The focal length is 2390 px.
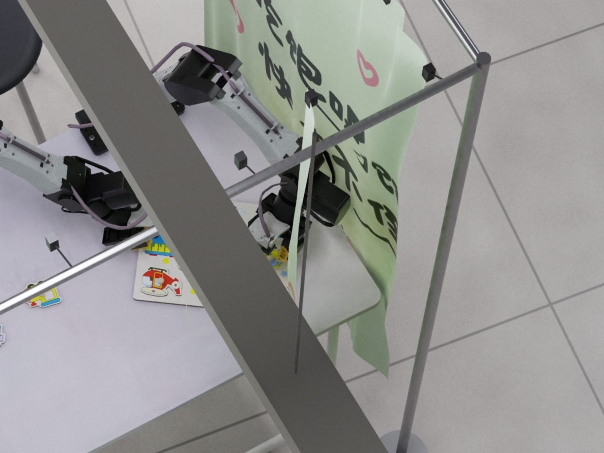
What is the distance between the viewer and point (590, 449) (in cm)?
515.0

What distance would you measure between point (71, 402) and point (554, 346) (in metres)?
1.312

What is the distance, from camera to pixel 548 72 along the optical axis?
18.157 feet

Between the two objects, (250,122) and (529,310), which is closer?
(250,122)

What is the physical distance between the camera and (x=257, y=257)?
2.597 meters

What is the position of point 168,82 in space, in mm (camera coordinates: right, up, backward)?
(-237, 255, -4233)

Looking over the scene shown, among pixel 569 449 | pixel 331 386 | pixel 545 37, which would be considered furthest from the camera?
pixel 545 37

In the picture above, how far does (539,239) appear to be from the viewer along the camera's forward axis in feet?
17.569

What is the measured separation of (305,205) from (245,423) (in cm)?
93.0

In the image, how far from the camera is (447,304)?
17.329 feet

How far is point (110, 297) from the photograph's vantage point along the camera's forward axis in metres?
4.461

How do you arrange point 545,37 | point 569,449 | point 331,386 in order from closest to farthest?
point 331,386 → point 569,449 → point 545,37

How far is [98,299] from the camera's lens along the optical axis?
4458 mm

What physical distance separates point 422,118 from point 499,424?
29.80 inches

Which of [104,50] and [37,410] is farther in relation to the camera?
[37,410]

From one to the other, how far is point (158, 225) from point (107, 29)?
24.4 cm

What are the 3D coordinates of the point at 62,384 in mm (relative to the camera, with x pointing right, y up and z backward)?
(-438, -290, -4386)

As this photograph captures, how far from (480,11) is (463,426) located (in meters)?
1.032

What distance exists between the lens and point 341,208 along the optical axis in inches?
169.25

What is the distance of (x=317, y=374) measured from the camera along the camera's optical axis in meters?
2.542

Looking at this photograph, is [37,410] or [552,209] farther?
[552,209]

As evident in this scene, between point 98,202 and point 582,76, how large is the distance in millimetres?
1603

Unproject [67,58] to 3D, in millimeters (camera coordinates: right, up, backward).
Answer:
(-264, 189, -2692)
